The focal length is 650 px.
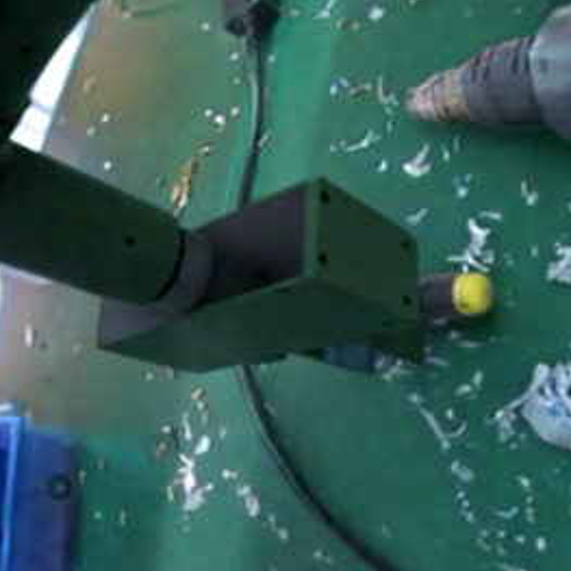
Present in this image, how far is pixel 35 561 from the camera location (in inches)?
23.95

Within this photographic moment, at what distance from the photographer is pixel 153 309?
11.94 inches

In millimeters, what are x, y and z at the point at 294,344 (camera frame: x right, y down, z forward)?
(4, 28, 314)

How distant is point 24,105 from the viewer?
203mm

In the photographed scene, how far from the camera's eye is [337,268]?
245 mm

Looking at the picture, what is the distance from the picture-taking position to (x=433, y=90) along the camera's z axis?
40.9cm

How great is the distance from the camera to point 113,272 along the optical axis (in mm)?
247

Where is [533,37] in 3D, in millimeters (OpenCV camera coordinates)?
(137, -146, 341)

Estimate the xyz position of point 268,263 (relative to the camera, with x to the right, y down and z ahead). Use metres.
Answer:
(-0.007, -0.008, 0.254)

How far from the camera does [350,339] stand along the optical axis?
0.999 feet

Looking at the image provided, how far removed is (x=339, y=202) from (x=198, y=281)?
0.224ft

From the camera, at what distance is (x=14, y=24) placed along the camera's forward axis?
0.161 meters

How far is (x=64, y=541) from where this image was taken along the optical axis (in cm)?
64.0
